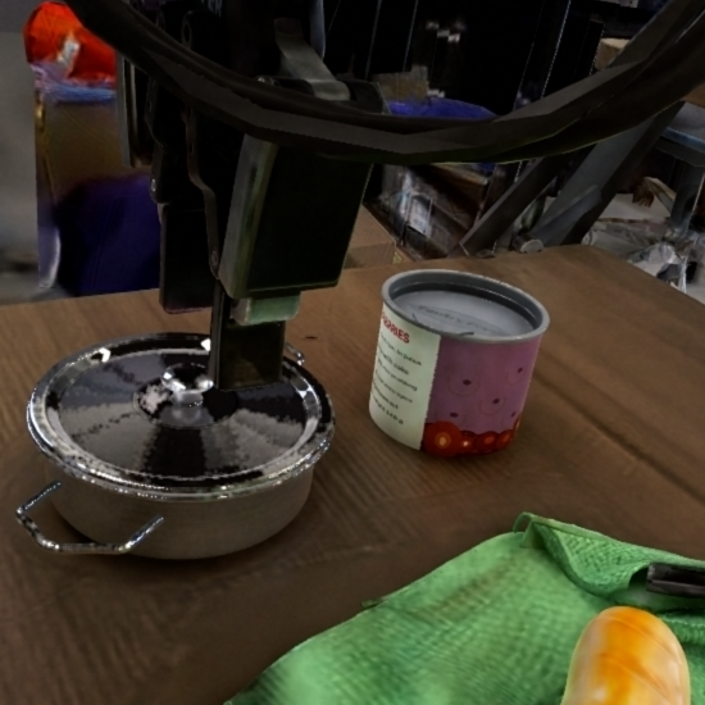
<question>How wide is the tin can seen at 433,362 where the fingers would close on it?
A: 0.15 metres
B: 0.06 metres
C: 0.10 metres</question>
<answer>B</answer>
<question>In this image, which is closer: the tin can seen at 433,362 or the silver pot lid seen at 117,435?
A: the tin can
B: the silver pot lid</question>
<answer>B</answer>
